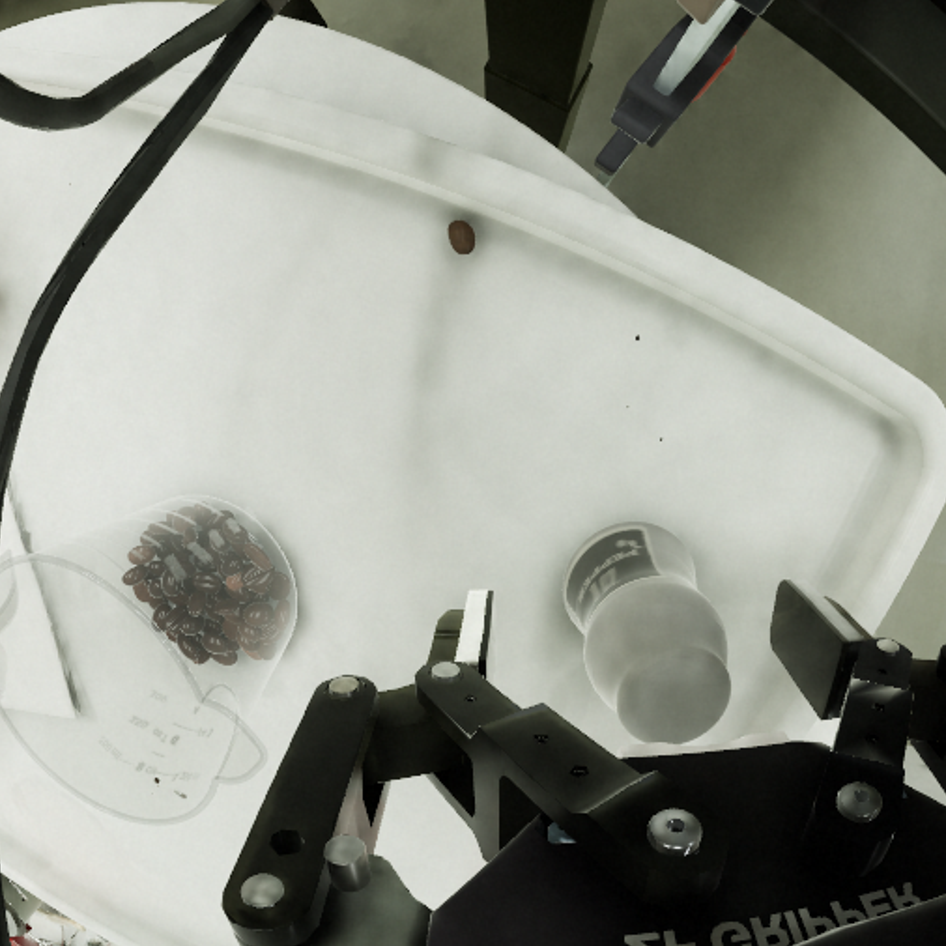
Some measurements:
Q1. Is the spot at pixel [43, 868] less than 20 cm away from the gripper tips or not? Reply YES or NO.
A1. NO

Q2. Fingertips to the spot at pixel [266, 356]: how far?
A2. About 14 cm.

Q3. Does the end effector have to travel left to line up with the spot at pixel [750, 537]? Reply YES or NO.
A3. NO

